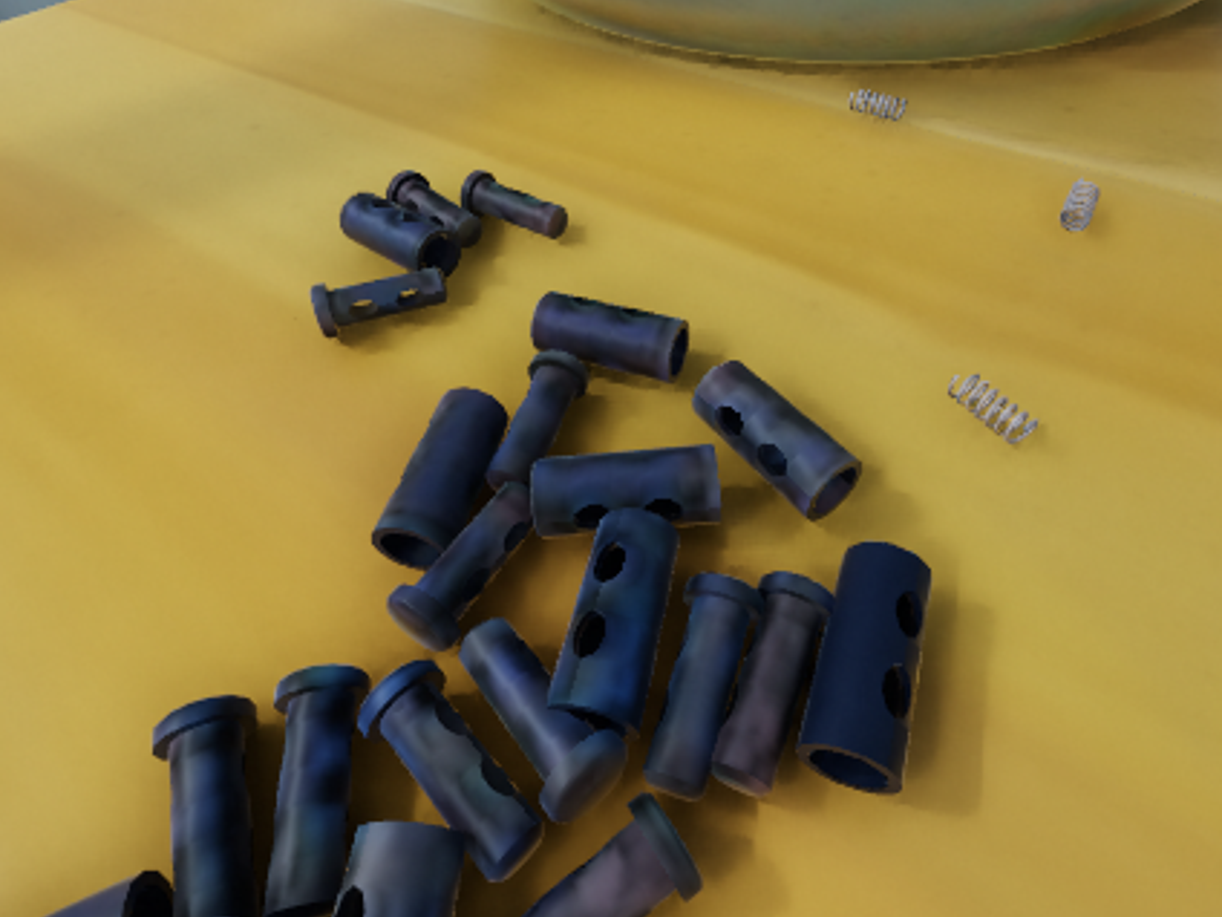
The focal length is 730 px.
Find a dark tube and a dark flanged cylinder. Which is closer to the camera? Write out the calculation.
Dark tube: at (563, 330), depth ≈ 8.7 cm
Dark flanged cylinder: at (327, 736), depth ≈ 5.7 cm
Compare the depths: 5.7 < 8.7
Answer: dark flanged cylinder
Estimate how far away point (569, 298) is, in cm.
9.0
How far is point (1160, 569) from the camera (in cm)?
7.0
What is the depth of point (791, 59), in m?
0.149
